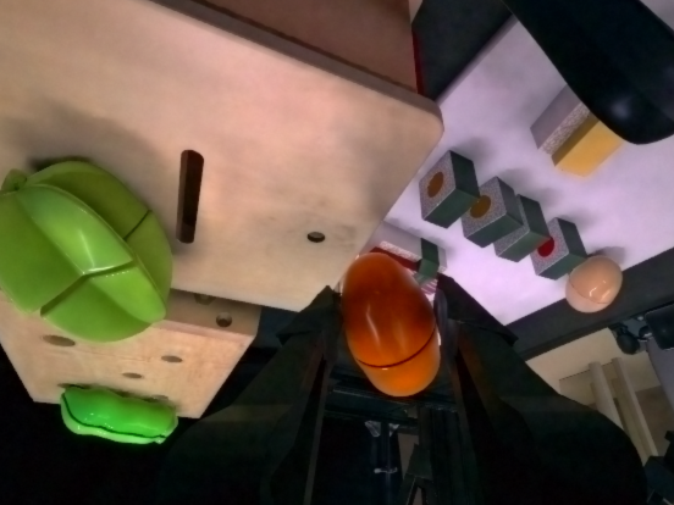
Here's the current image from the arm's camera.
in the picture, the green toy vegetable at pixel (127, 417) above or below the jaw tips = below
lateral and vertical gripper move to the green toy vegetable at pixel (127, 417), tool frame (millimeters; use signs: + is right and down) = (-187, +170)
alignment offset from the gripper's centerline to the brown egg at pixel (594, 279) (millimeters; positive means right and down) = (+184, +120)
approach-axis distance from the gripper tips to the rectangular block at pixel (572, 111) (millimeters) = 107
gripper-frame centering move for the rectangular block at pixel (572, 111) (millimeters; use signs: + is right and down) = (+103, -40)
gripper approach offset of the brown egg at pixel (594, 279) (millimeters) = 163
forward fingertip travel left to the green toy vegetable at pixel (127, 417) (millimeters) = 64
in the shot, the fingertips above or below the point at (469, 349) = above
